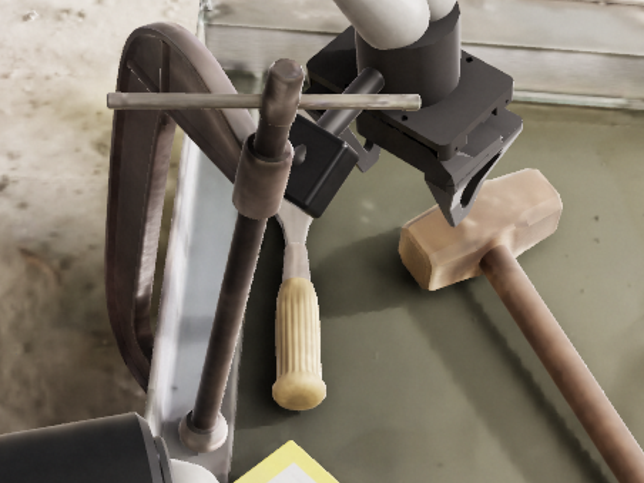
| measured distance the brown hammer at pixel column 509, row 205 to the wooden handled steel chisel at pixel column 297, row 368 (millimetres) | 176 |
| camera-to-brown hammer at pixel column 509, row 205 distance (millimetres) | 919 |
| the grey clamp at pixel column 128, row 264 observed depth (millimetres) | 872 |
